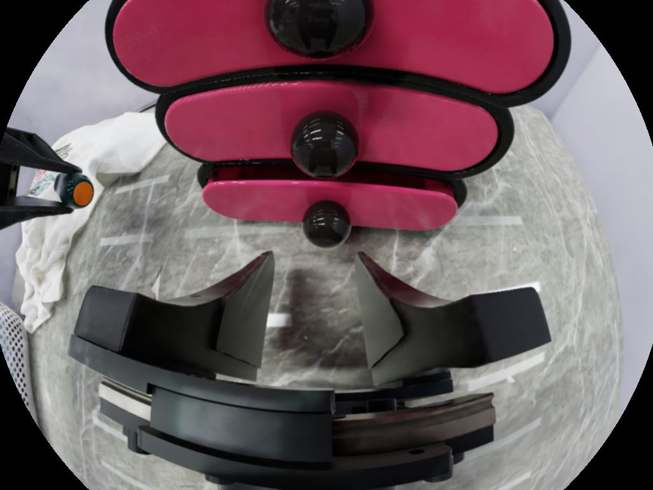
Give me the range from the camera to pixel (288,457). Give it in mm. Reply in plain English. -> That's 22 mm.
Which has the larger depth value, pixel (374,232) or pixel (184,97)? Reply in plain English. -> Probably pixel (374,232).
Not the pixel distance, the real one: how far is pixel (288,457) from the long green screwdriver at (81,189), in mm? Reply in plain English. -> They're about 189 mm apart.
Which of the two, pixel (142,275) or the long green screwdriver at (81,189), is further from the camera? Reply in plain English. -> It's pixel (142,275).
Estimate the camera's range to pixel (364,256). Give it in mm. Reply in plain English. -> The depth is 135 mm.
